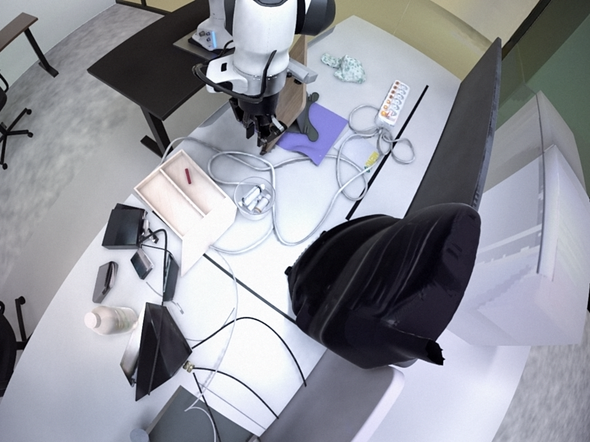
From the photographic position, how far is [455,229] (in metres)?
0.35

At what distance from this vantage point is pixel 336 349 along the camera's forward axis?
0.41 metres

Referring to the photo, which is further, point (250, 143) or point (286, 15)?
point (250, 143)

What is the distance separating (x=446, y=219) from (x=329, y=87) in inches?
33.49

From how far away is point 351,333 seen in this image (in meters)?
0.38

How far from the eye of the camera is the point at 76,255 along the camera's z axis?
4.268ft

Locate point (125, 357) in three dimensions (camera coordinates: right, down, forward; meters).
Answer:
(-0.476, 0.383, 0.597)

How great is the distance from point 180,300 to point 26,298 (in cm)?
156.6

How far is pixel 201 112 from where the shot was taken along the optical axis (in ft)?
5.75

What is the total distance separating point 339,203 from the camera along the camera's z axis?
85.5 cm

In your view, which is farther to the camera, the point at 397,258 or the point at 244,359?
the point at 244,359

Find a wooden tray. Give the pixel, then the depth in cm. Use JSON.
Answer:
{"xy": [162, 189], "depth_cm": 76.7}

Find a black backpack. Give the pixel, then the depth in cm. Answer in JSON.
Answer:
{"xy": [392, 269], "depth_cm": 40.2}

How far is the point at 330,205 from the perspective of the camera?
83.8 centimetres

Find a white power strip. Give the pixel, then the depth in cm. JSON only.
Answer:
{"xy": [391, 118], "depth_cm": 96.8}

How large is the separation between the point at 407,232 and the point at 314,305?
0.852 ft

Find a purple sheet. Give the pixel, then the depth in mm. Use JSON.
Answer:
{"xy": [327, 134], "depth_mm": 937}

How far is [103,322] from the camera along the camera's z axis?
18.73 inches

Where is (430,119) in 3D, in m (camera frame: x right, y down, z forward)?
(0.614, -0.462, 1.070)

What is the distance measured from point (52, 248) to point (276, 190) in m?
1.62

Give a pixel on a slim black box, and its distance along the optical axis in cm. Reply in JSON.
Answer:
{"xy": [172, 273], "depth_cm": 67.9}

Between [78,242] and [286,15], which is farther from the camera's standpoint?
[78,242]
